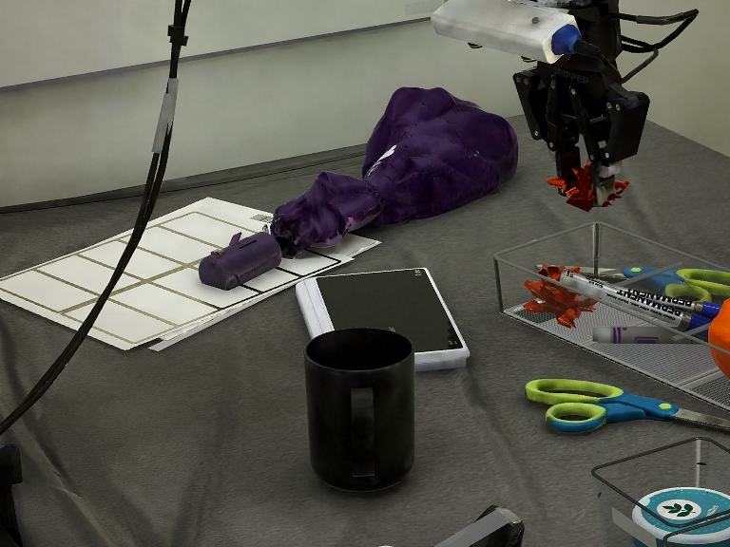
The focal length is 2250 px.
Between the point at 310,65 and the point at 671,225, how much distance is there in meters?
0.442

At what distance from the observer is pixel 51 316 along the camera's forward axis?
1.994 metres

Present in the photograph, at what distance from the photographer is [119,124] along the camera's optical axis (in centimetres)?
229.5

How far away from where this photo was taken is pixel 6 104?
2234 millimetres

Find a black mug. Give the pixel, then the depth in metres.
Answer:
(378,415), 1.637 metres

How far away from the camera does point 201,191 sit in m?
2.304

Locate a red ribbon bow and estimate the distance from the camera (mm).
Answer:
[579, 188], 1871 mm

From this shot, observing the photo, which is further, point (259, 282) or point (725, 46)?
point (725, 46)

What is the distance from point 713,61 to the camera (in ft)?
8.546

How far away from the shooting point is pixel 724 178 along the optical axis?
229.5 centimetres

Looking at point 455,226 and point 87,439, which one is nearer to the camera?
point 87,439

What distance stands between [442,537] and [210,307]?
471 millimetres

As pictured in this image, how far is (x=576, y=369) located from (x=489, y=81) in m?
0.676

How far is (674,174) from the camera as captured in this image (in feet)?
7.577

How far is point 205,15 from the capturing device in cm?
229.7

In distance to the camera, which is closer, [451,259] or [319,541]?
[319,541]

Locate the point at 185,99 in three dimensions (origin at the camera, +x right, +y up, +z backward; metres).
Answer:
(-0.185, 0.180, -2.320)

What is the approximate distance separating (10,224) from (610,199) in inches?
26.52

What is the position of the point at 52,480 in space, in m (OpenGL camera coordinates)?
(-0.235, -0.155, -1.689)
